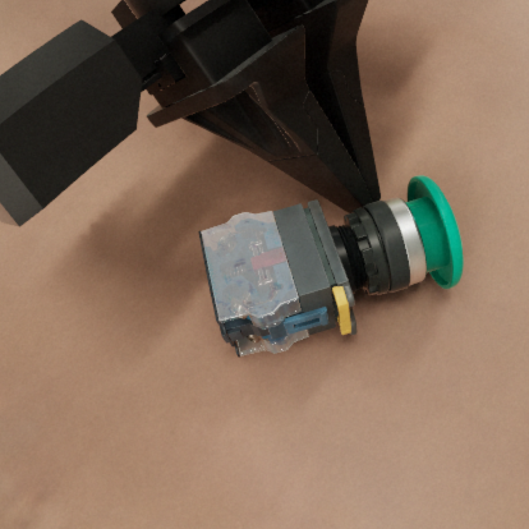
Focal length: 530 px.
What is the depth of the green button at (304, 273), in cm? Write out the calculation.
Real span ≈ 7.5 cm
Opposite edges: (211, 293), (461, 240)
Span in the image = √((461 − 211)² + (293 − 240)²) = 256 px
Distance = focal length × real span ÷ span in the image = 530 × 7.5 ÷ 256 = 15.5 cm
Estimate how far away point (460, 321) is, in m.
0.173
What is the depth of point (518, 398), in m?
0.154
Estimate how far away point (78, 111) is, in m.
0.097
